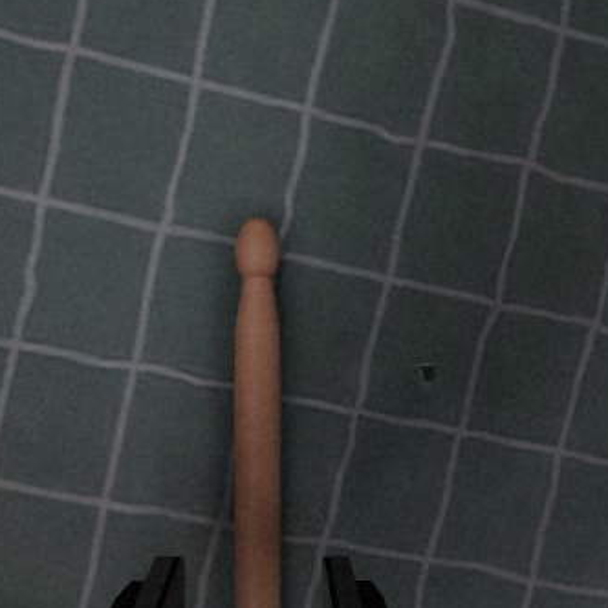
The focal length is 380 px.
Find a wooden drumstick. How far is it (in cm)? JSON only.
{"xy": [260, 233], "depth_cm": 11.6}
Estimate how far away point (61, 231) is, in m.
0.126
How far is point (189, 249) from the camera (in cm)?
12.8
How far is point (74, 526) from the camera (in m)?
0.131
